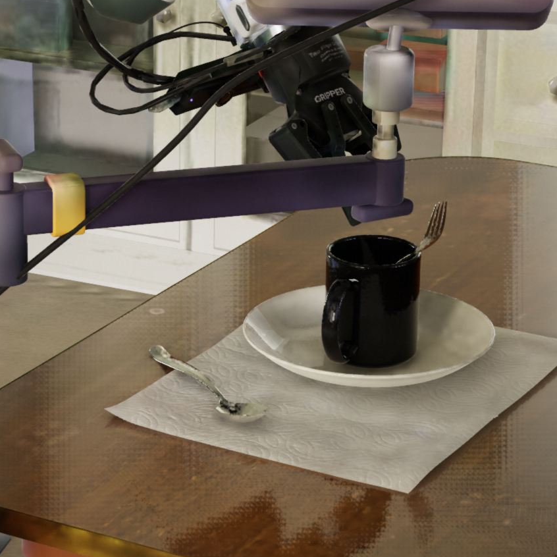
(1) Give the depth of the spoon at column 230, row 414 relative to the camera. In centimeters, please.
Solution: 191
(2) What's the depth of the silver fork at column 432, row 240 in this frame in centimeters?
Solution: 200
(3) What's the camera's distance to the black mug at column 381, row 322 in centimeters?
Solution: 202
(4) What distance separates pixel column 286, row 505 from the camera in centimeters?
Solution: 180
